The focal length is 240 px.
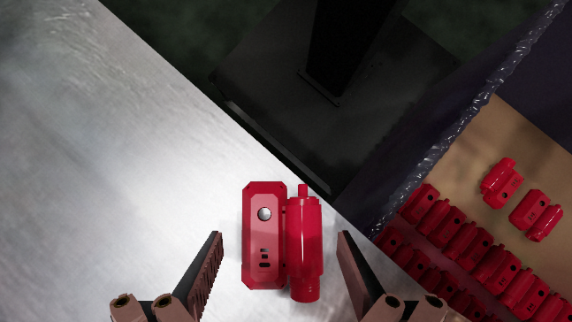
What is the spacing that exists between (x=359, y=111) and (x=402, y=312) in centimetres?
69.5

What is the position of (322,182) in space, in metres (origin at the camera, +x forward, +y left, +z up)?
(0.872, -0.135, -0.082)

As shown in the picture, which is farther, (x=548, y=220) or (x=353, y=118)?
(x=353, y=118)

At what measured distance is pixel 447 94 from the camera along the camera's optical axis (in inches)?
19.07

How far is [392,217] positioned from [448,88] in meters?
0.37

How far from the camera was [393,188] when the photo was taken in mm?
352

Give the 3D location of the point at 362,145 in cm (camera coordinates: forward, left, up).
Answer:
(72.1, -23.3, 4.5)

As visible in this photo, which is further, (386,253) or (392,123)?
(392,123)

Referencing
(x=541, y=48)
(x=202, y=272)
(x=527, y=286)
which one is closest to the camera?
(x=202, y=272)

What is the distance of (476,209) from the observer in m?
0.51

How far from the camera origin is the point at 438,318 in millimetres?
93

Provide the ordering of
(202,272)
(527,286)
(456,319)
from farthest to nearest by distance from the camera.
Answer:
(527,286), (456,319), (202,272)

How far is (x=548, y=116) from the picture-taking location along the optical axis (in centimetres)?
50.5

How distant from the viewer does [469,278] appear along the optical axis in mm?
492

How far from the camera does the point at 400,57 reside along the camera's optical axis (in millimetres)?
761

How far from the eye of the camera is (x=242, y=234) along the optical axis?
203mm

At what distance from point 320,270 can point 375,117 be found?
0.64m

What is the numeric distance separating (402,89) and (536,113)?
12.22 inches

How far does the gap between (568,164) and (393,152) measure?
395mm

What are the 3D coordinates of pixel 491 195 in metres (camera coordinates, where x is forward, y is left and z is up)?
(0.504, -0.436, -0.073)

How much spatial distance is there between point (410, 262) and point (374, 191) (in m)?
0.19

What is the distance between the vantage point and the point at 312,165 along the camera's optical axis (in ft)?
2.33

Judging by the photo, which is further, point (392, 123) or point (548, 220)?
point (392, 123)
